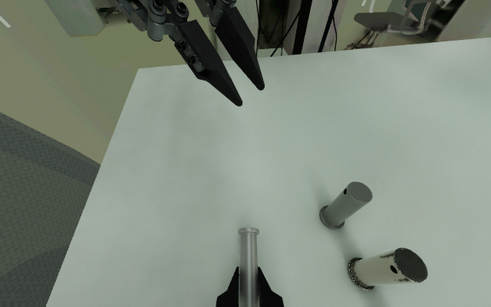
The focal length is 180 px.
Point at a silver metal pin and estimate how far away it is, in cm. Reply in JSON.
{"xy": [373, 268], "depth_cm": 13.6}
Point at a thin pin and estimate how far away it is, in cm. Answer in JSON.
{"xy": [251, 247], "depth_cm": 13.8}
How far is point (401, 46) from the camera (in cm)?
48.8
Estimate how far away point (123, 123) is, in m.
0.30
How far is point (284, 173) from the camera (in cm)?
23.6
